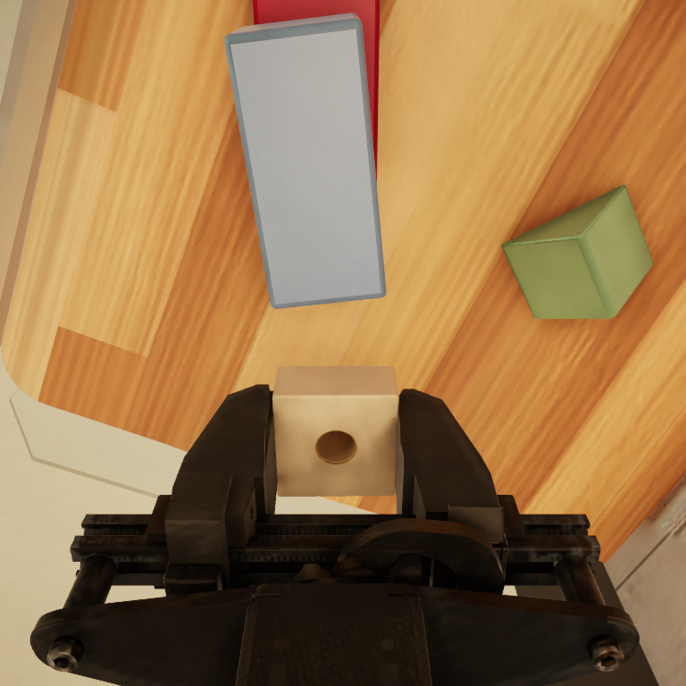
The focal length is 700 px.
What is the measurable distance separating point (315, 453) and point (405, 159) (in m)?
0.092

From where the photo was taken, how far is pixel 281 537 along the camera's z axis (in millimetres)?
134

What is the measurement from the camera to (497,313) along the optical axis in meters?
0.229

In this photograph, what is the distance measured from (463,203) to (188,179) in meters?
0.082

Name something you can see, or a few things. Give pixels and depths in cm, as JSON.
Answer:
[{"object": "beige block", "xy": [353, 403], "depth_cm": 16.1}, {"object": "blue block", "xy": [329, 138], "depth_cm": 14.6}, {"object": "green triangle", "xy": [597, 251], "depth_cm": 20.0}]

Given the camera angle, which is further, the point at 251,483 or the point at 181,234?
the point at 181,234

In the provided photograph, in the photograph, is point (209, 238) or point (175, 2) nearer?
point (175, 2)

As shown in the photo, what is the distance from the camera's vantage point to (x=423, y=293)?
0.739 ft

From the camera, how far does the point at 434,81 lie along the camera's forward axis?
196 mm

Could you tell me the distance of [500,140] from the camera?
0.667ft

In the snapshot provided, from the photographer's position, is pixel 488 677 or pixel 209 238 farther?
pixel 209 238

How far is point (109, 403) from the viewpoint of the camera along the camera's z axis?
24.3 centimetres

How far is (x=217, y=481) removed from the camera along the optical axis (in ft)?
0.442

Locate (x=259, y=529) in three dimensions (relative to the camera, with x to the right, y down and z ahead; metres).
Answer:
(-0.017, 0.037, 0.139)

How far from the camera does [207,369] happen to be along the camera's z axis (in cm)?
23.7

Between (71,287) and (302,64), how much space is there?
0.120 metres

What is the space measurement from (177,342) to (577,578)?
14.9cm

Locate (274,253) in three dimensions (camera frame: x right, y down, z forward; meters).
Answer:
(-0.015, -0.020, 0.157)
